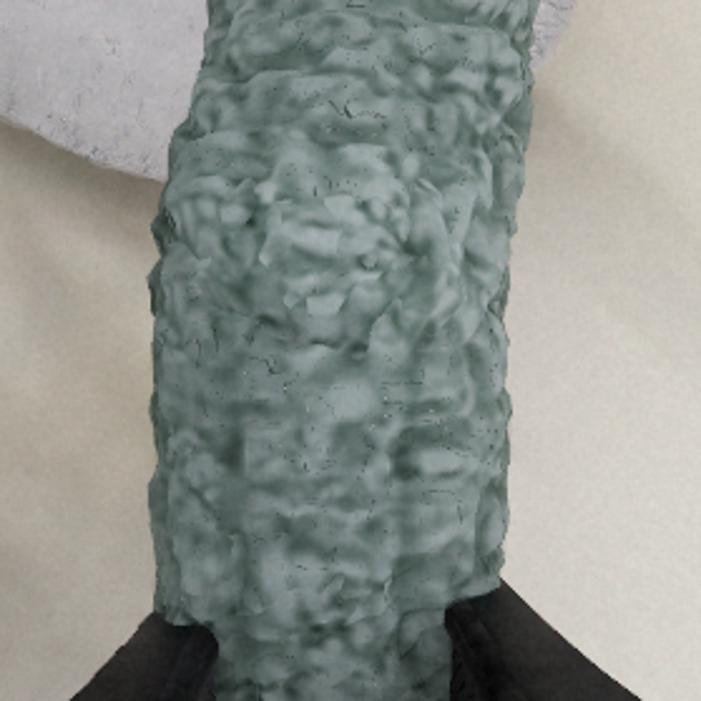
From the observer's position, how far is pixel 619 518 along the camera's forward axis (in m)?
0.235

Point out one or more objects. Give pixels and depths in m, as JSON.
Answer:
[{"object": "green scarf", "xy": [330, 214], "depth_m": 0.101}]

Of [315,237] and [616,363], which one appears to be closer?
[315,237]

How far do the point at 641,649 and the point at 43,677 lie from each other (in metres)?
0.109

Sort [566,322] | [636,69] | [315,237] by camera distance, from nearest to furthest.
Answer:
[315,237], [566,322], [636,69]

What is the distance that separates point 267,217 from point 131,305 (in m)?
0.154

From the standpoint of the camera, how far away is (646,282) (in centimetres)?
25.3

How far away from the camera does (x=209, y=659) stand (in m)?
0.101

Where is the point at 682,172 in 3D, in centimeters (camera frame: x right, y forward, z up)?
(7.0, 26.3, 3.7)

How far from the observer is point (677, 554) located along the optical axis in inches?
9.16

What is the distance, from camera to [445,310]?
10.3 centimetres

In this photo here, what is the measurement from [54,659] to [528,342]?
10.8cm

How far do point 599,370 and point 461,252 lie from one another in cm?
14.8

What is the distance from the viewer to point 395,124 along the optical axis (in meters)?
0.105

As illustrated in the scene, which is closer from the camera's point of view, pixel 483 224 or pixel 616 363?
pixel 483 224

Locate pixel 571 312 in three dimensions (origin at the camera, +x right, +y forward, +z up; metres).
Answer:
(0.044, 0.251, 0.008)

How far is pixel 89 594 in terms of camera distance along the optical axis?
231 mm

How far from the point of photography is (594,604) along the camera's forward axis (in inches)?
9.02
